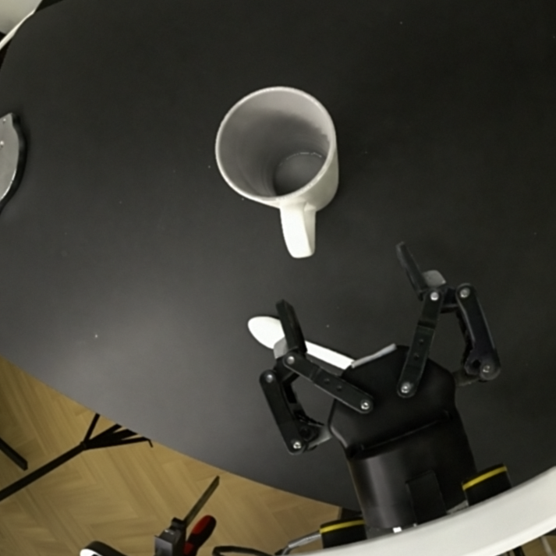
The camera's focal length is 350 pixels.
(1) Compute the depth of the white mug located at <292, 156> in camera coordinates. (Unit: cm) Leave out the unit.
Solution: 34.5
(2) Find the distance between the spot at <129, 419> and the camera. (Unit: cm) Leave out the unit.
Solution: 42.1
(3) Is the spot at <189, 331> more in the foreground than the spot at <255, 123>? Write 1 for yes and 0 for no.
Solution: 0
(4) Could you check which is nearer to the camera, the spot at <345, 542> or the spot at <286, 335>?
Solution: spot at <345, 542>
(5) Check: the spot at <153, 191> nearer than 90cm to camera? Write 1 for yes and 0 for no.
Solution: 1
(6) Give me the range from the camera to the spot at <429, 35>. (Unit: cm) Leave out the unit.
Solution: 30.6
